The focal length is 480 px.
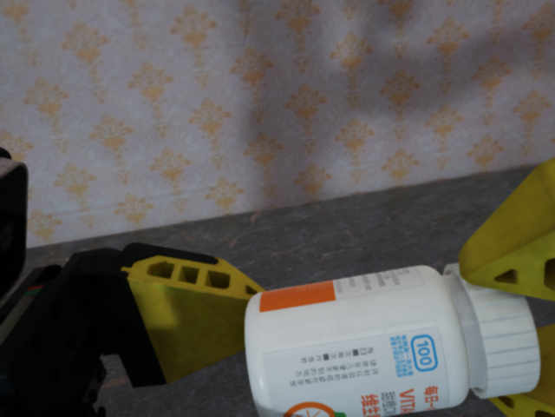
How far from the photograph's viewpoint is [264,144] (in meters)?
0.730

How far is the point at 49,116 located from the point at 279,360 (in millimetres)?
642

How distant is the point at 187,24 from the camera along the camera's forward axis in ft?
2.094

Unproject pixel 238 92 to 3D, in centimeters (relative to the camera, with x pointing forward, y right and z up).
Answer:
(68.8, -5.7, 16.6)

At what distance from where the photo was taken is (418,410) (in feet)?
0.468

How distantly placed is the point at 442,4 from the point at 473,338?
64.4 cm

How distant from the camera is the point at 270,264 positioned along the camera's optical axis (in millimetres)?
636

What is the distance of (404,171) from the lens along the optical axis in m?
0.781

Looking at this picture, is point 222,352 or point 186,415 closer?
point 222,352

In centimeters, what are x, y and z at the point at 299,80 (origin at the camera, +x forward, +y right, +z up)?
(69.1, 3.2, 18.4)

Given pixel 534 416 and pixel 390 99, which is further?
pixel 390 99

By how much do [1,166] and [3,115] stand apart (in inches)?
24.56

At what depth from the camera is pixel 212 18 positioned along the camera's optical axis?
0.639m

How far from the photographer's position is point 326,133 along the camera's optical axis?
0.734 meters

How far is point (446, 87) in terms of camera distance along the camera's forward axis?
0.724 m

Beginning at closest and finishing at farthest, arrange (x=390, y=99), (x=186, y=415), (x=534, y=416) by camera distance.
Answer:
(x=534, y=416) < (x=186, y=415) < (x=390, y=99)

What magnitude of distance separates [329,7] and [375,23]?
0.230 ft

